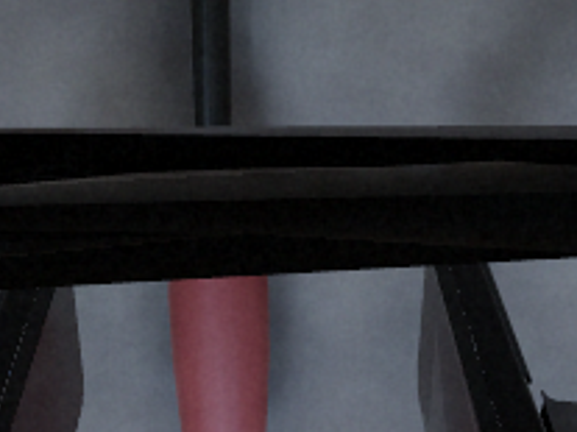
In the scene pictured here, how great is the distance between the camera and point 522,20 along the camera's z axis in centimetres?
12.6

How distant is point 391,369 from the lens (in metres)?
0.151

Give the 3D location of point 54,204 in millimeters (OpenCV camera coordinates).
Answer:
(-5, 0, 22)

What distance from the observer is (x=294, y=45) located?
0.415 feet

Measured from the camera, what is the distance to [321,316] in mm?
146

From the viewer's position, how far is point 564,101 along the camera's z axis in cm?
13.1

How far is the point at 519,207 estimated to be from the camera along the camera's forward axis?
25 mm

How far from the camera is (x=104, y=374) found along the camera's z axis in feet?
0.492

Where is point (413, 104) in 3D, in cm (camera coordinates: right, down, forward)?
(1.6, -1.5, 13.1)

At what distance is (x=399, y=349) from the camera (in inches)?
5.88

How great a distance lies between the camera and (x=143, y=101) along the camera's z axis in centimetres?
12.9

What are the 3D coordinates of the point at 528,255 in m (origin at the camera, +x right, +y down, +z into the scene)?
(0.006, 0.001, 0.027)
